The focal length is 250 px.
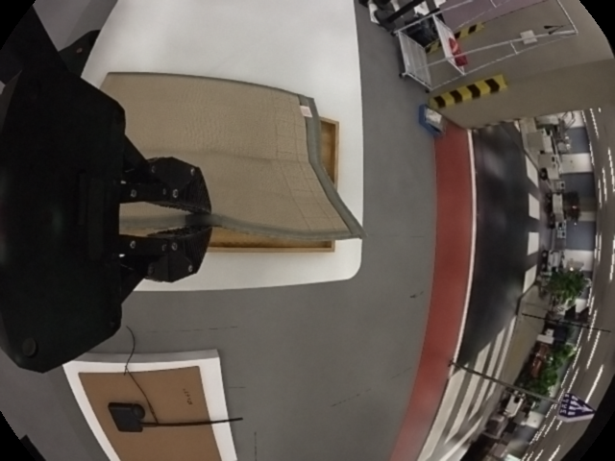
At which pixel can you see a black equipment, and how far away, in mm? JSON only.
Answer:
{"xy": [129, 412], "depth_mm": 743}

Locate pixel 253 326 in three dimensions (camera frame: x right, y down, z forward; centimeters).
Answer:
(-28.9, 50.9, 121.8)

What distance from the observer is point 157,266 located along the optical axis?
0.108 metres

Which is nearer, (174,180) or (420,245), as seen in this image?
(174,180)

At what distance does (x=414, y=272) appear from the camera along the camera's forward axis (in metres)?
1.820

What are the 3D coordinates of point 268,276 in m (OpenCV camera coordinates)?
(-0.070, 0.082, 0.431)

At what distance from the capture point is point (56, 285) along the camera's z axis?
0.038m

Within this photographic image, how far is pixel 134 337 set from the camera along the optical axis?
911 mm

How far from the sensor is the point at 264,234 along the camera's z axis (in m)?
0.242

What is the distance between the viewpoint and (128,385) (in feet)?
2.622

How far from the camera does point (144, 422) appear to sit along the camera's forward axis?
31.98 inches

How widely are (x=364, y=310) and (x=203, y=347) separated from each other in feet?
3.441

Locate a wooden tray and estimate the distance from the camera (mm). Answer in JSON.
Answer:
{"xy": [313, 250], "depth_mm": 442}

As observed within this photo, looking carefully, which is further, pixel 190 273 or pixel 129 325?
pixel 129 325

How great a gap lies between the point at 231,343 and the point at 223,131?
45.13 inches

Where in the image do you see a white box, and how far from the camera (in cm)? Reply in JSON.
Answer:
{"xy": [91, 361], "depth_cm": 72.7}

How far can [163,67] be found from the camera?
0.319 metres

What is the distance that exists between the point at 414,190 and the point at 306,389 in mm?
1656

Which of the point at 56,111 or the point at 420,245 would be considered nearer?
the point at 56,111

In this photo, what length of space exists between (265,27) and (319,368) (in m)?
1.695
